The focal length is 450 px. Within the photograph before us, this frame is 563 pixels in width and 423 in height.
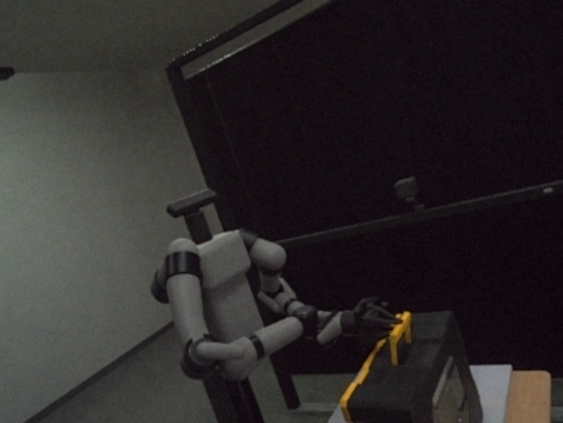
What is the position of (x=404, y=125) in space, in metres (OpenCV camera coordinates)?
(0.597, -0.420, 2.186)

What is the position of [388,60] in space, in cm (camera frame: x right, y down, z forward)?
(50.9, -71.8, 214.0)

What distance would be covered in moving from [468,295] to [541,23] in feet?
4.20

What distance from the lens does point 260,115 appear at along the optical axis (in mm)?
2604

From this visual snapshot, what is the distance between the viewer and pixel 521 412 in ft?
3.90

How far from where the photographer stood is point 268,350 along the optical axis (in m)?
1.06

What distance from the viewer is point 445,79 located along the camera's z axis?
2.06 meters

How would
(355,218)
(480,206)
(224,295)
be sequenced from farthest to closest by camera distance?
(355,218)
(480,206)
(224,295)

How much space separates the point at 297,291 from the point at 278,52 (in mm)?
1441

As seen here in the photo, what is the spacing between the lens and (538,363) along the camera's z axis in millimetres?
2180

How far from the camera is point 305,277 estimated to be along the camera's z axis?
2.76m

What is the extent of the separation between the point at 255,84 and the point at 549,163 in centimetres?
154.4

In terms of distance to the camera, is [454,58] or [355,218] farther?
[355,218]

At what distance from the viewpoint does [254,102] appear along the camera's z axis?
102.40 inches

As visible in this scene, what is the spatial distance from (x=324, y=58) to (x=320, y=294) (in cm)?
136.3

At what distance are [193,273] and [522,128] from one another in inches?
62.98

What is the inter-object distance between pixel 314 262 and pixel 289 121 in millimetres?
847

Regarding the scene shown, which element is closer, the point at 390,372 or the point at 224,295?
the point at 390,372

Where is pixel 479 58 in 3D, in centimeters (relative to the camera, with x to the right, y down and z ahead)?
(85.2, -65.8, 193.1)

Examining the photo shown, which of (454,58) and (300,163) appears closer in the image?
(454,58)

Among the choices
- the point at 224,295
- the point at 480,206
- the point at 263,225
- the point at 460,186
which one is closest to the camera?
the point at 224,295

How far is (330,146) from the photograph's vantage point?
2.46 metres

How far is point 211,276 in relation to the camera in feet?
4.07
